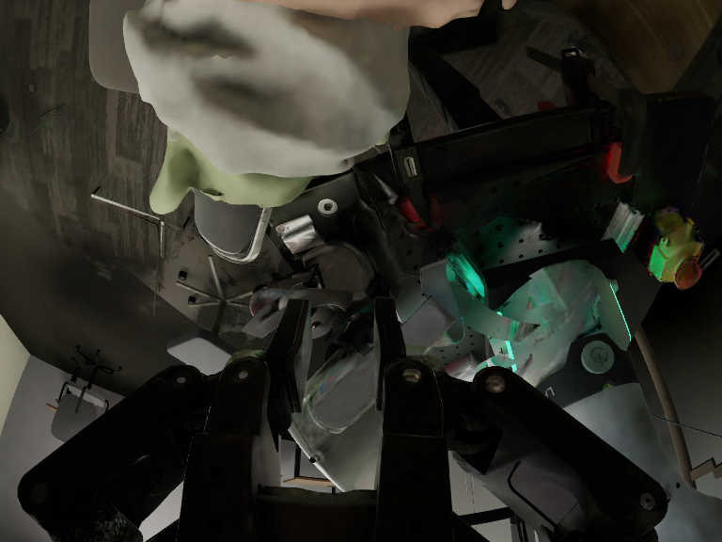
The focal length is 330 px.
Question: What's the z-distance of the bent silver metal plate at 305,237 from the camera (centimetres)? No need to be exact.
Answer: 34 centimetres

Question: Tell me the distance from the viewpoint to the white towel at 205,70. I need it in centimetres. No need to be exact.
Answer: 12 centimetres

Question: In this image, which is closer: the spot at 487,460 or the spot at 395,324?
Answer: the spot at 487,460

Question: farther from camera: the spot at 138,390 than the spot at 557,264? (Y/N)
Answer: N

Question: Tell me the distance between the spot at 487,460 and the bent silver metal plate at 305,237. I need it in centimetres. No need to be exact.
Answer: 30 centimetres

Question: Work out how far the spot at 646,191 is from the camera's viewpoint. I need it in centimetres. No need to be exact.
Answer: 29 centimetres

